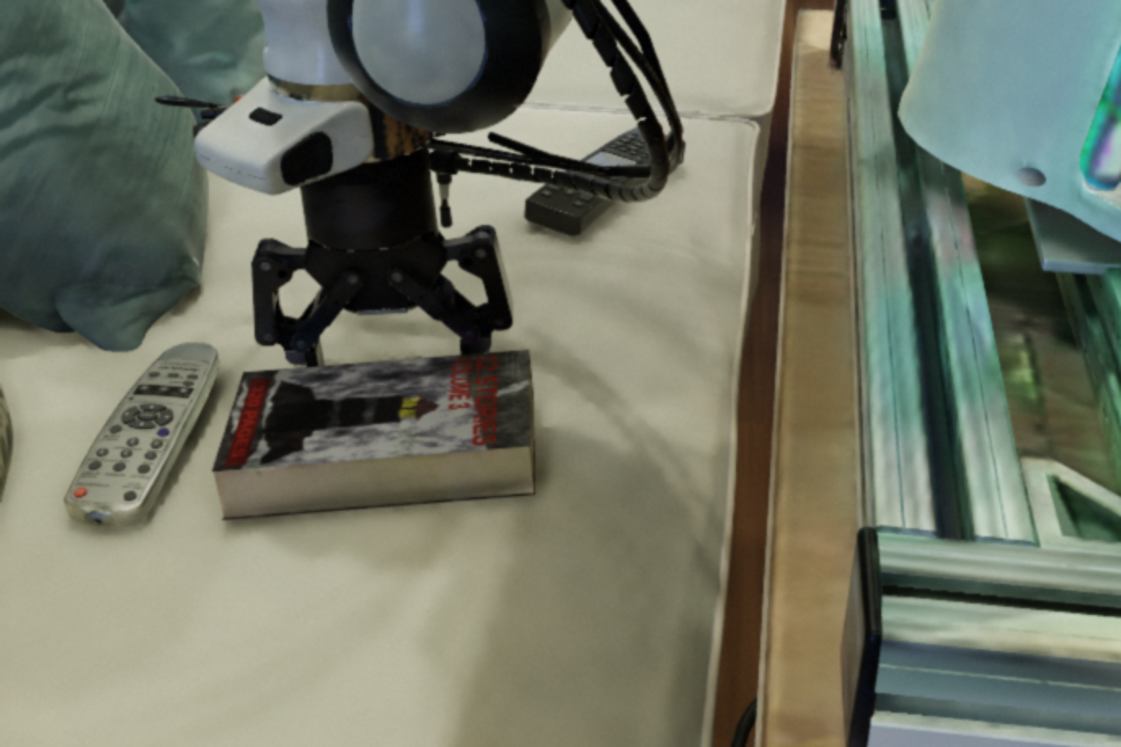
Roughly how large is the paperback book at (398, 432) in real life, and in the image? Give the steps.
True size ≈ 17.4 cm
Opposite edges: (218, 447), (533, 422)
Apparent size = √((533 − 218)² + (447 − 422)²) = 316 px
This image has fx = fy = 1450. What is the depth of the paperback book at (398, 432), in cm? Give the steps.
Depth = focal length × true size / apparent size = 1450 × 17.4 / 316 = 79.8 cm
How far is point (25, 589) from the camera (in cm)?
75.3
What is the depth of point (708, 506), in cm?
84.1
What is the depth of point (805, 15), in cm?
80.0
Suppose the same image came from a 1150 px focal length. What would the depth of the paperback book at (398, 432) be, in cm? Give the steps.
Depth = focal length × true size / apparent size = 1150 × 17.4 / 316 = 63.3 cm
